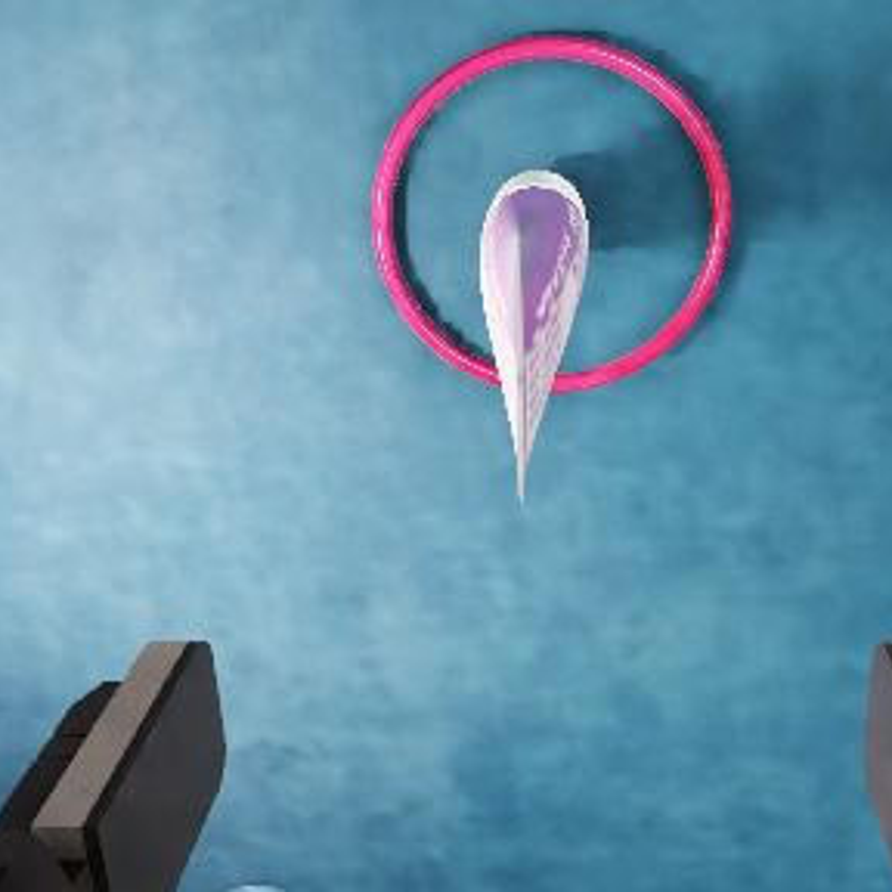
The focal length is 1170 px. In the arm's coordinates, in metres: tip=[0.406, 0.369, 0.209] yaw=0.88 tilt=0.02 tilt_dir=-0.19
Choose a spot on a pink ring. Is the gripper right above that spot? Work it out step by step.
Pink ring: at (435, 94)
Going straight down, the gripper lands at: (557, 347)
Error right in the image ≈ -0.039 m
Error up in the image ≈ 0.046 m
Image right, in the arm's axes = (cos(yaw), sin(yaw)) = (cos(0.88), sin(0.88)) = (0.637, 0.771)
Image up, in the arm's axes = (-sin(yaw), cos(yaw)) = (-0.771, 0.637)
Move = error right × image right + error up × image up = -0.039 × (0.637, 0.771) + 0.046 × (-0.771, 0.637) = (-0.060, -0.001) m
Target = tip + move = (0.406, 0.369) + (-0.060, -0.001) = (0.346, 0.368) m
Distance to move = √((-0.060)² + (-0.001)²) = 0.060 m
Lined up (within 0.02 m)? 0.060 ≥ 0.02, so no
